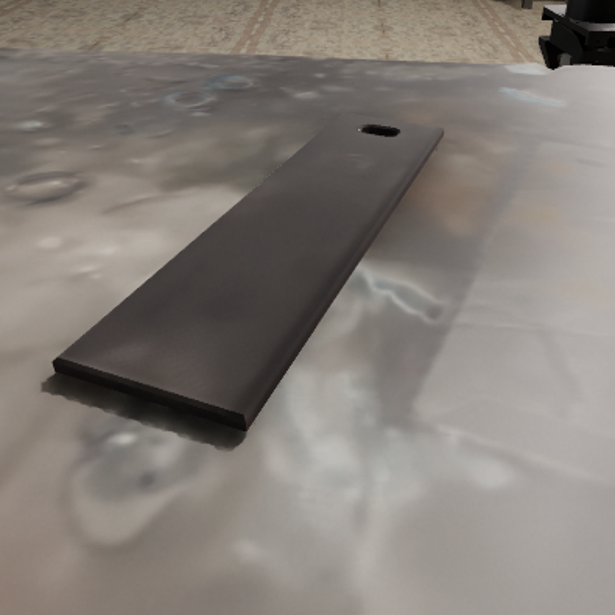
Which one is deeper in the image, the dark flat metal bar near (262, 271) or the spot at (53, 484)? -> the dark flat metal bar near (262, 271)
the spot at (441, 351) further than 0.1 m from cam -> yes
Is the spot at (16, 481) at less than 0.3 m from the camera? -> yes
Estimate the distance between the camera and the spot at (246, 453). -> approx. 0.120 m
